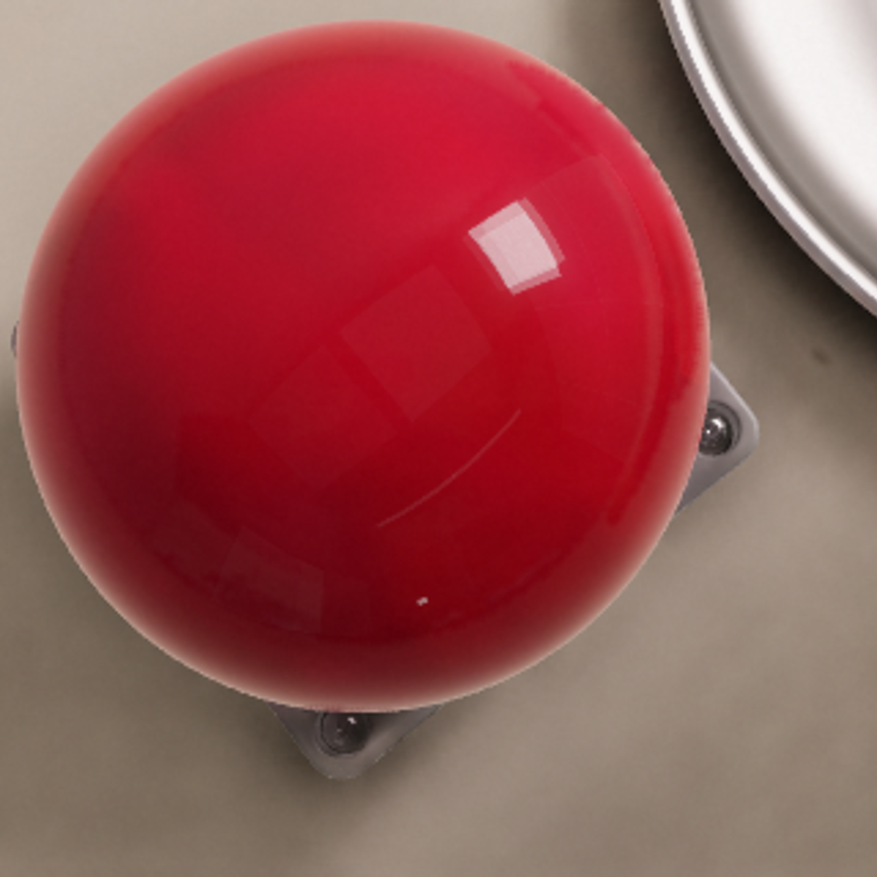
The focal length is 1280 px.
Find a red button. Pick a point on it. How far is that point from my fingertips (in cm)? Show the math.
Where the fingertips would meet: pixel (471, 553), depth ≈ 12.0 cm
Red button: pixel (341, 316), depth ≈ 13.4 cm
Forward = object depth − fingertip depth = 13.4 − 12.0 = 1.4 cm
Right of the fingertips ≈ -1.4 cm
Down from the fingertips ≈ -2.4 cm
Distance = √(forward² + right² + down²) = √(1.4² + (-1.4)² + (-2.4)²) = 3.1 cm
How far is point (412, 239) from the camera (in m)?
0.136
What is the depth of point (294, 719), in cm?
18.2
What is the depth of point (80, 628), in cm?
20.6
